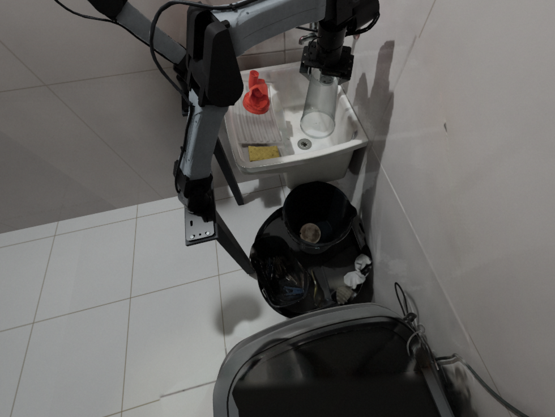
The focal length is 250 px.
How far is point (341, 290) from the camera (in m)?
0.94
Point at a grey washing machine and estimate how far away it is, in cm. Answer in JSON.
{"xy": [345, 321], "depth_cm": 59.3}
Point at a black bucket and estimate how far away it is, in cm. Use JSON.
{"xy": [334, 211], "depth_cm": 106.1}
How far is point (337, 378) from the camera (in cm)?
55.3
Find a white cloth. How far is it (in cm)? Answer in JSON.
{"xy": [351, 277], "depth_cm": 94.5}
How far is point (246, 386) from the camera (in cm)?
55.8
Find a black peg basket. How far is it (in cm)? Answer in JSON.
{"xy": [275, 299], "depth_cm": 96.3}
